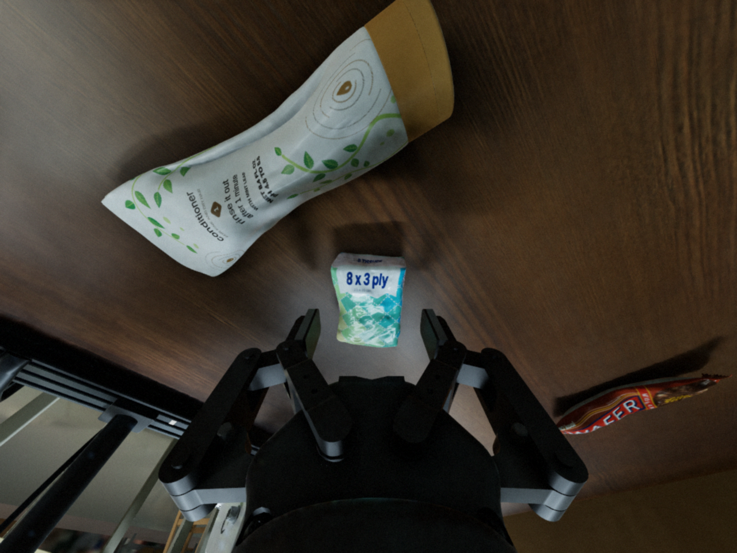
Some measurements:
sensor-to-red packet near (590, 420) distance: 26.5 cm
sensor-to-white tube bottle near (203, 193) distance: 12.2 cm
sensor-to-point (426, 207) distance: 15.7 cm
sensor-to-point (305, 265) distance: 18.1 cm
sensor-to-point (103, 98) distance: 12.5 cm
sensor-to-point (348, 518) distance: 4.3 cm
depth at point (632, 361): 24.7 cm
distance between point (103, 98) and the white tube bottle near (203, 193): 7.9 cm
